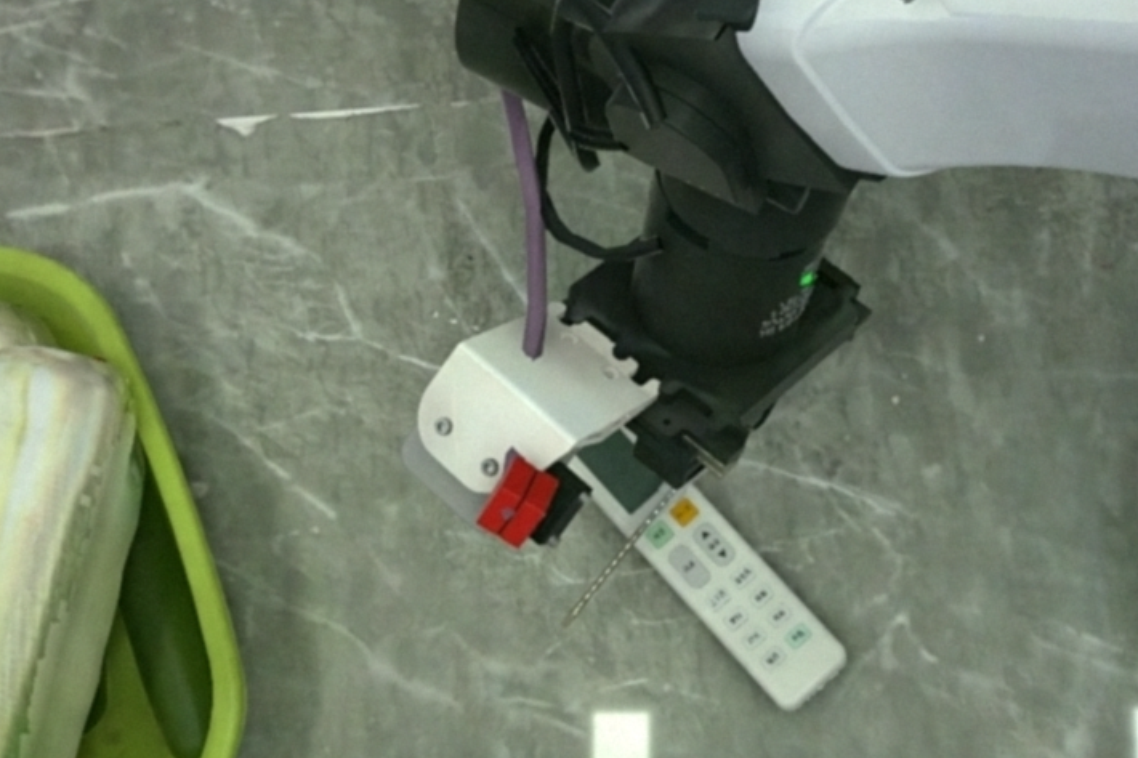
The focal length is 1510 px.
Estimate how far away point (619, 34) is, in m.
0.345
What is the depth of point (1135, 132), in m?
0.271
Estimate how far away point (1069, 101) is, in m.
0.275
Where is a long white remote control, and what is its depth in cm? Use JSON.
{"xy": [698, 576], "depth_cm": 62.1}
